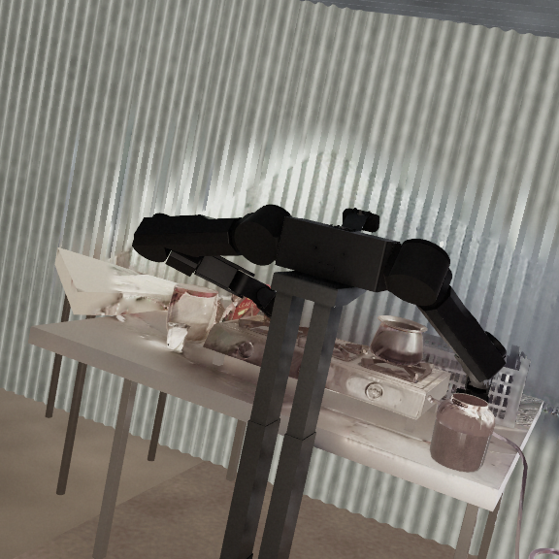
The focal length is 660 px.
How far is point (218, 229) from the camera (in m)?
1.641
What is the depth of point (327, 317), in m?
1.419
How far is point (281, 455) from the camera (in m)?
1.469
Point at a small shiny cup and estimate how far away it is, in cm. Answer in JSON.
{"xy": [174, 332], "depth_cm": 230.5}
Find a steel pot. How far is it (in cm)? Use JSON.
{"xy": [399, 341], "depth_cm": 208.9}
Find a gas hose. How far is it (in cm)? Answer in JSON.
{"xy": [516, 555], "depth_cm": 201.7}
